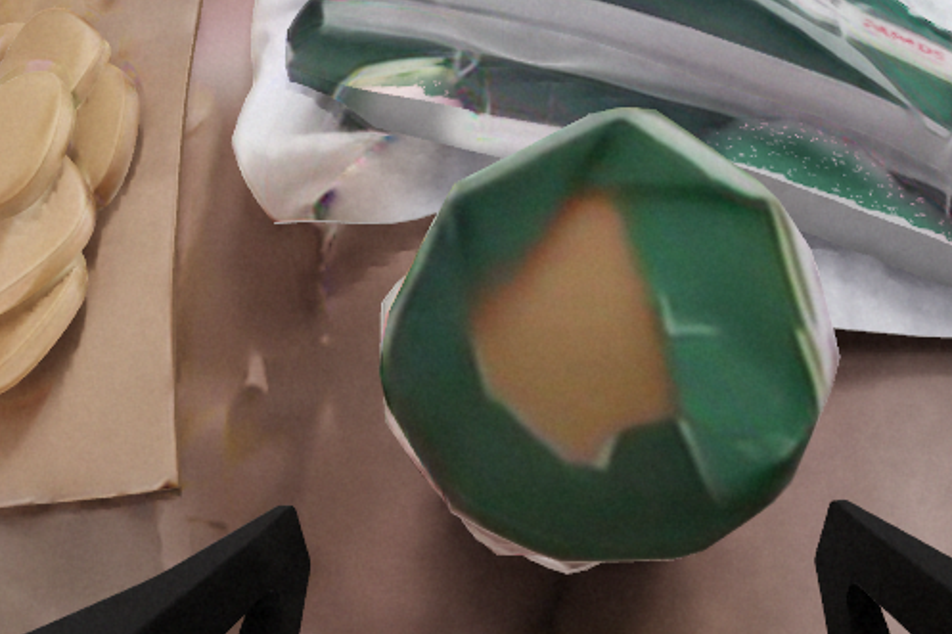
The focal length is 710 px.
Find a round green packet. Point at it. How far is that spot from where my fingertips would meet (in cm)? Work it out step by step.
Where the fingertips would meet: pixel (563, 538), depth ≈ 11.4 cm
Round green packet: pixel (688, 401), depth ≈ 13.9 cm
Forward = object depth - fingertip depth = 13.9 - 11.4 = 2.5 cm
Right of the fingertips ≈ 2.6 cm
Down from the fingertips ≈ -2.1 cm
Total distance = sqrt(forward^2 + right^2 + down^2) = sqrt(2.5^2 + 2.6^2 + (-2.1)^2) = 4.2 cm
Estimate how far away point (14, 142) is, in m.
0.266
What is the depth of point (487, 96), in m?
0.270
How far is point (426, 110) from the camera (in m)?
0.280
